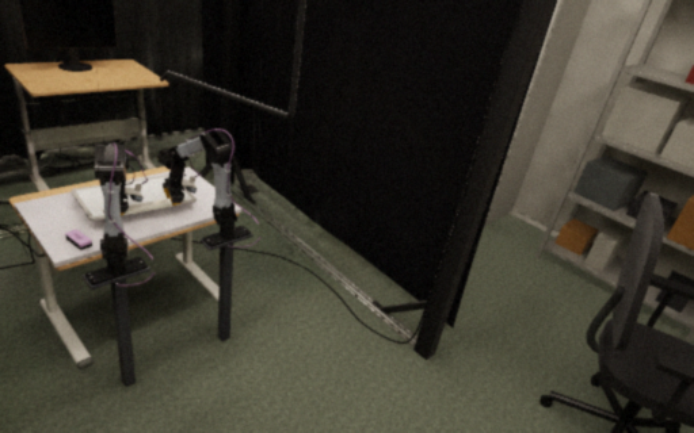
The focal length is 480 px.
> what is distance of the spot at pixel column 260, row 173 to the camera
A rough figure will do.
3.6 meters
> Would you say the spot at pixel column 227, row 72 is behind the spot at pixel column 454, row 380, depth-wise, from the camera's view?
Yes
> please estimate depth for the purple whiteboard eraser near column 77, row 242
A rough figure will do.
1.8 meters
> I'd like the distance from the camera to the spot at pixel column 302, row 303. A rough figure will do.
2.7 meters
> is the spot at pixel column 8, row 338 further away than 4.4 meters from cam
No
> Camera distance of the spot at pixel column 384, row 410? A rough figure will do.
2.1 meters
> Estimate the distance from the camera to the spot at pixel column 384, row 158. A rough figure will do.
2.5 meters
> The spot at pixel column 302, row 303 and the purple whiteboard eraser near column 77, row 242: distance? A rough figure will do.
1.2 meters
